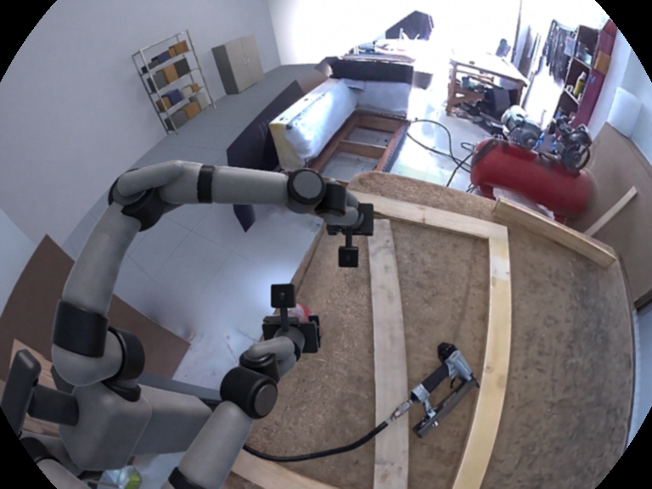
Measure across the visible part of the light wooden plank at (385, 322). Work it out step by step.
Real span ≈ 8.1 cm
Edges: (372, 323), (403, 322)
Apparent span = √((403 − 372)² + (323 − 322)²) = 31 px
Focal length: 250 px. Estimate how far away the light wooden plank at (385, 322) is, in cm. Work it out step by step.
Distance = focal length × real span / apparent span = 250 × 8.1 / 31 = 65.3 cm
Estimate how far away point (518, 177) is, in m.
1.25
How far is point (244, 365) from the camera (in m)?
0.32
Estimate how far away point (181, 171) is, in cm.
32.1
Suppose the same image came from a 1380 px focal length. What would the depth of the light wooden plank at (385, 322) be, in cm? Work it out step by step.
Distance = focal length × real span / apparent span = 1380 × 8.1 / 31 = 360.6 cm
